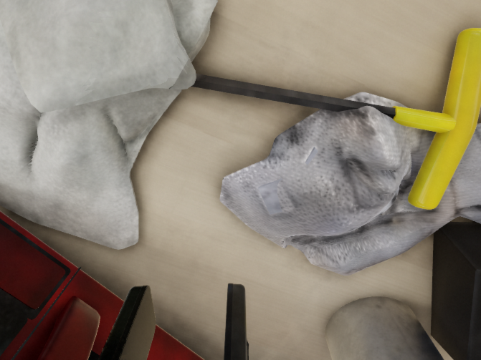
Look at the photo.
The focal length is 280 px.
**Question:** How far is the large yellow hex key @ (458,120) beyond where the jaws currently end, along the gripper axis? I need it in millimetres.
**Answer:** 116 millimeters

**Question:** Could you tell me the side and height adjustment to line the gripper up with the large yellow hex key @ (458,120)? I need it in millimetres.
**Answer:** right by 175 millimeters and up by 45 millimeters

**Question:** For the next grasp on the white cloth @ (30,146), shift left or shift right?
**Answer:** left

